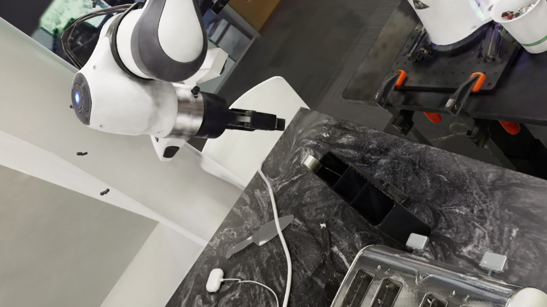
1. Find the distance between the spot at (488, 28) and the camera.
38.8 inches
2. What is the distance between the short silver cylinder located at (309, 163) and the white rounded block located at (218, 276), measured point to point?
17.4 inches
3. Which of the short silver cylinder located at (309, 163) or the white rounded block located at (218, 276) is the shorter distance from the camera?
The short silver cylinder
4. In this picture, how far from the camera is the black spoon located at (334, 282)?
38.6 inches
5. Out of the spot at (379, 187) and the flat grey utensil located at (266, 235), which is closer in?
The spot at (379, 187)
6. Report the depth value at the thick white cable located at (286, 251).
44.6 inches
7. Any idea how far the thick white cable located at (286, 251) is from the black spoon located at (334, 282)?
7.1 inches
